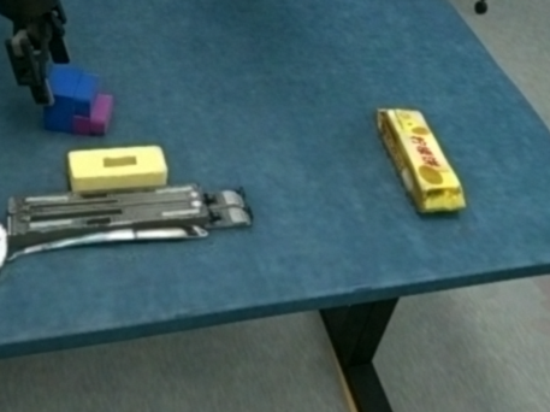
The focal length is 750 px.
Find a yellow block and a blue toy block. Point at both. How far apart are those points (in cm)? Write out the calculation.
Yellow block: pixel (123, 166), depth ≈ 91.2 cm
Blue toy block: pixel (63, 82), depth ≈ 95.9 cm
Gap in the image plane ≈ 14.2 cm
Depth gap = 95.9 - 91.2 = 4.7 cm
Distance = sqrt(gap in the image plane^2 + depth gap^2) = sqrt(14.2^2 + 4.7^2) = 15.0 cm
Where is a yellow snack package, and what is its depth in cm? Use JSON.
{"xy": [417, 171], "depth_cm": 101.8}
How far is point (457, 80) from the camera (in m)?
1.30
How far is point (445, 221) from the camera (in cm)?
102.9
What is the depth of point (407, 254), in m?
0.96
